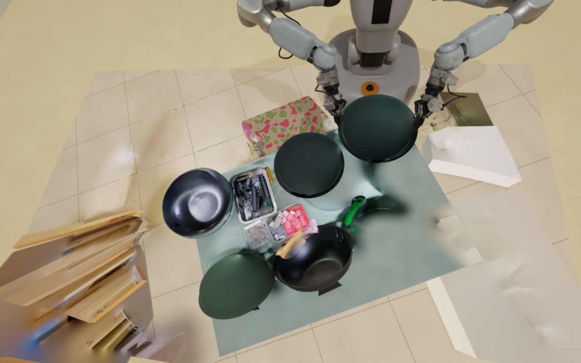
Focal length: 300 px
[request] Find the depth of the clear box at (251, 225).
A. 1.4m B. 2.4m
[reply] A. 1.4m
[request] Find the depth of the point at (511, 11).
A. 0.6m B. 1.1m
[reply] B. 1.1m
[request] Find the depth of the dark green wok at (383, 124).
A. 3.1m B. 1.4m C. 4.8m D. 2.1m
[reply] B. 1.4m
[request] Find the depth of the black wok at (324, 265).
A. 2.3m B. 1.2m
[reply] B. 1.2m
[request] Find the depth of the green pan at (243, 272).
A. 0.6m B. 1.1m
[reply] B. 1.1m
[request] Find the depth of the white container at (469, 144).
A. 2.6m B. 1.5m
[reply] B. 1.5m
[request] For the log: distance between the green pan at (243, 272) and the dark green wok at (383, 124)?
A. 0.6m B. 0.9m
[reply] B. 0.9m
